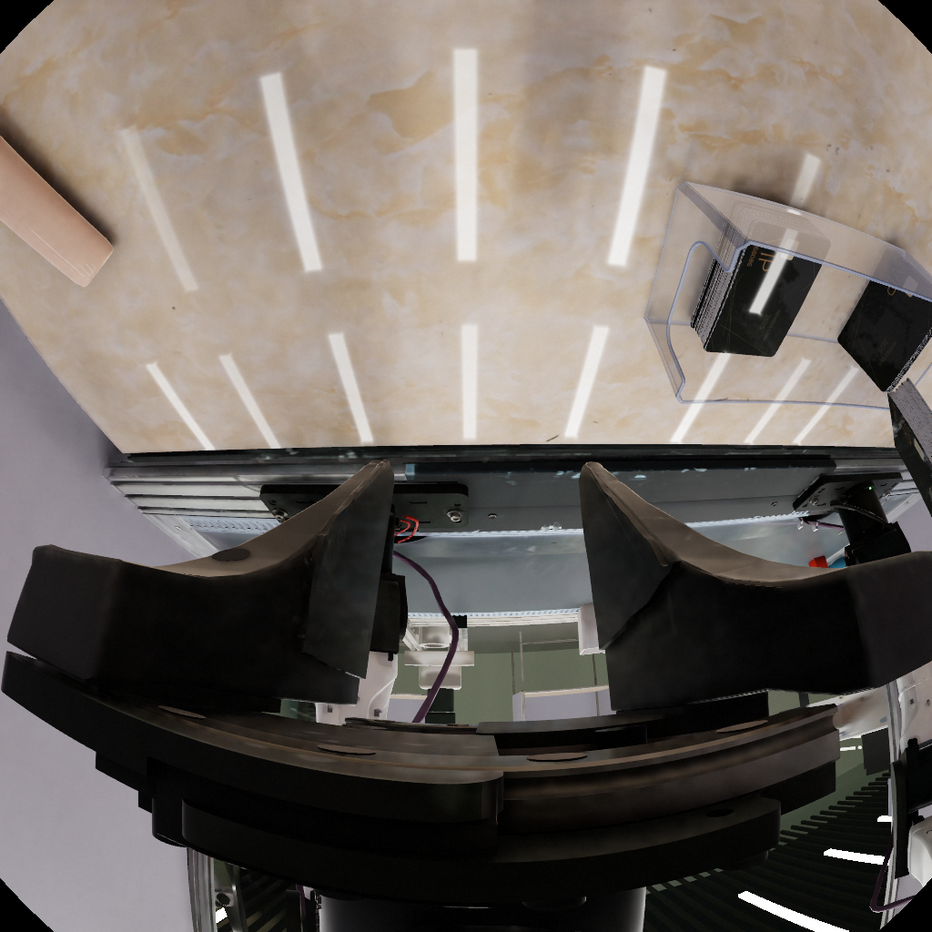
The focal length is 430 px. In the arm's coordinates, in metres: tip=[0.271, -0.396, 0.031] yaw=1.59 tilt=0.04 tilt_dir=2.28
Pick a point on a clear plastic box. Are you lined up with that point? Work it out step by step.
Clear plastic box: at (809, 354)
Spot straight below the gripper: (474, 264)
Offset right in the image ≈ 0.222 m
Offset up in the image ≈ -0.035 m
Image right, in the arm's axes = (cos(yaw), sin(yaw)) = (cos(1.59), sin(1.59)) = (-0.019, 1.000)
Image up, in the arm's axes = (-sin(yaw), cos(yaw)) = (-1.000, -0.019)
Move = offset right × image right + offset up × image up = 0.222 × (-0.019, 1.000) + (-0.035) × (-1.000, -0.019) = (0.031, 0.223) m
Target = tip + move = (0.271, -0.396) + (0.031, 0.223) = (0.302, -0.173) m
Length of the move = √(0.031² + 0.223²) = 0.225 m
Lined up (within 0.02 m)? 0.225 ≥ 0.02, so no
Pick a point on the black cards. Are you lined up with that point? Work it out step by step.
Black cards: at (703, 303)
Spot straight below the gripper: (474, 264)
Offset right in the image ≈ 0.130 m
Offset up in the image ≈ -0.013 m
Image right, in the arm's axes = (cos(yaw), sin(yaw)) = (cos(1.59), sin(1.59)) = (-0.019, 1.000)
Image up, in the arm's axes = (-sin(yaw), cos(yaw)) = (-1.000, -0.019)
Move = offset right × image right + offset up × image up = 0.130 × (-0.019, 1.000) + (-0.013) × (-1.000, -0.019) = (0.011, 0.130) m
Target = tip + move = (0.271, -0.396) + (0.011, 0.130) = (0.282, -0.266) m
Length of the move = √(0.011² + 0.130²) = 0.130 m
Lined up (within 0.02 m)? 0.130 ≥ 0.02, so no
